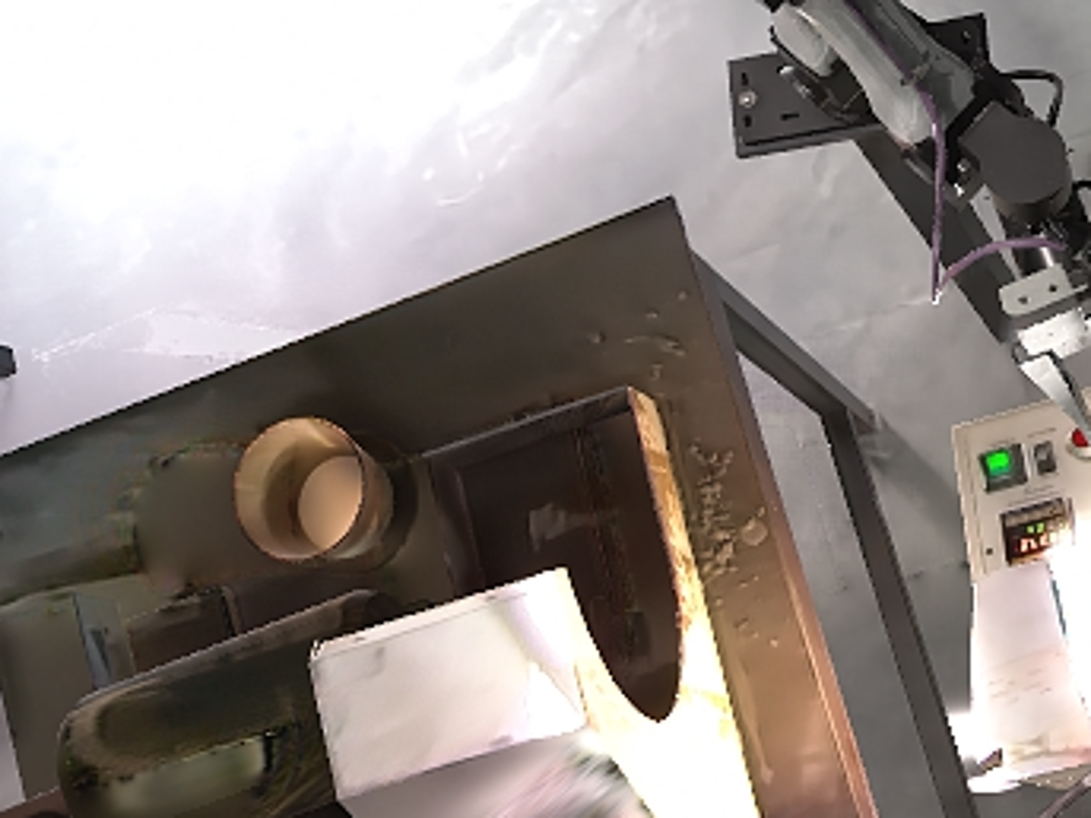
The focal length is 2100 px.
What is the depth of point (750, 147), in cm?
168.3
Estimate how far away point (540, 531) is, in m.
1.755
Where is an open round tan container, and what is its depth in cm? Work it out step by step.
Position in the image: (299, 486)
Endpoints: (231, 489), (393, 489)
Span in the image = 393 - 231 = 162 px
Physical span ~ 13.2 cm
Depth = focal length * physical span / span in the image = 2100 * 13.2 / 162 = 171.1 cm
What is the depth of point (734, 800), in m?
1.633
